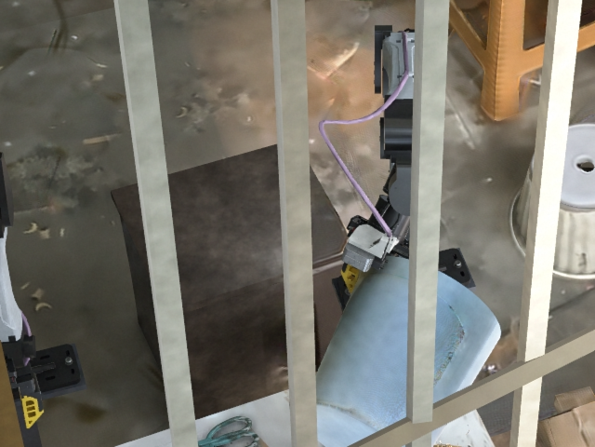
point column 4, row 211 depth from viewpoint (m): 2.92
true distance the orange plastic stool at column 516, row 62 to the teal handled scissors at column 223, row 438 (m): 1.43
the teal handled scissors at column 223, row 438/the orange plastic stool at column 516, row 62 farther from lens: orange plastic stool
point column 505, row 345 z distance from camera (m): 4.05
